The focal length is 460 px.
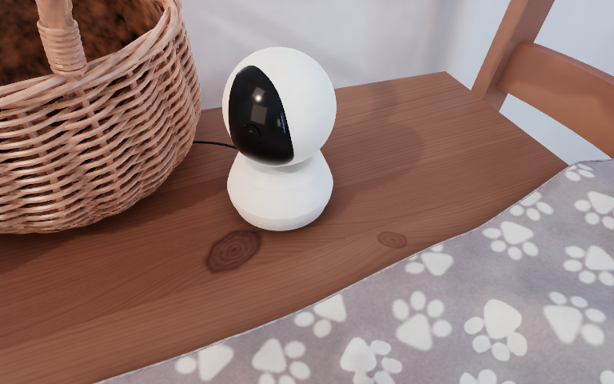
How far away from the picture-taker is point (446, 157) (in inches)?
14.51

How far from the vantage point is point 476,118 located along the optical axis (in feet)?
1.346

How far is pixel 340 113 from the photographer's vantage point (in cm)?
41.4

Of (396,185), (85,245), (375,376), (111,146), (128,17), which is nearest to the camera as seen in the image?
(375,376)

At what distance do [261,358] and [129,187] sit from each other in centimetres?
13.3

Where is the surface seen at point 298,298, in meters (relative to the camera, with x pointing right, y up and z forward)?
(-0.005, -0.063, 0.270)

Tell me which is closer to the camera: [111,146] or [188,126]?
[111,146]

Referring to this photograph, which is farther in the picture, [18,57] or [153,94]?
[18,57]

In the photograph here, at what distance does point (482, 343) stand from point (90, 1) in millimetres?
373

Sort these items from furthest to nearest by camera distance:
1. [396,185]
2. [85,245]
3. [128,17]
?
[128,17]
[396,185]
[85,245]

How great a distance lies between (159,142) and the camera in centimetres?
29.6

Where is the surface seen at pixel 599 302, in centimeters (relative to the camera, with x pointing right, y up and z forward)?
(16.3, -6.1, 25.6)

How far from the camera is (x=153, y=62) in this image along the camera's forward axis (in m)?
0.268

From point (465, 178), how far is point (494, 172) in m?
0.025

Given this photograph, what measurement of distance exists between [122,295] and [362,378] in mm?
145

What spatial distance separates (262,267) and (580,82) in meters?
0.357

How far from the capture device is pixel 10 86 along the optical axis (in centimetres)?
21.9

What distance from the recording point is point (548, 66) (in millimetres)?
459

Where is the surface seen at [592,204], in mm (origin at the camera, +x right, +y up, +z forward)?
(195, -8, 314)

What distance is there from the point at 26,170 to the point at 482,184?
29.8 centimetres

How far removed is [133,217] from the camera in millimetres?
317

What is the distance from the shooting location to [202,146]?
0.375 m

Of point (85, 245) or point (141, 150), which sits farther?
point (85, 245)
